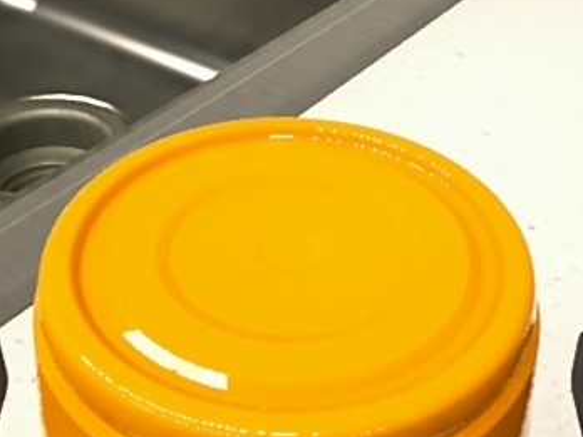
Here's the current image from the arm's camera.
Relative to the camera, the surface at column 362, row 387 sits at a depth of 9.2 centimeters.
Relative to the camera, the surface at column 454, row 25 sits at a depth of 41.9 centimeters.
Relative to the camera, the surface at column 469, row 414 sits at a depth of 9.2 centimeters.
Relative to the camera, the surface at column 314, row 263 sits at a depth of 10.7 centimeters.
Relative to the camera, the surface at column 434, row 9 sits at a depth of 42.7 centimeters.
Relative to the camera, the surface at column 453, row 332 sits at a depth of 9.8 centimeters.
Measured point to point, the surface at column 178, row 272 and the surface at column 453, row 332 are 3.1 centimeters apart.
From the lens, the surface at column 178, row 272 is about 10.5 centimeters away.
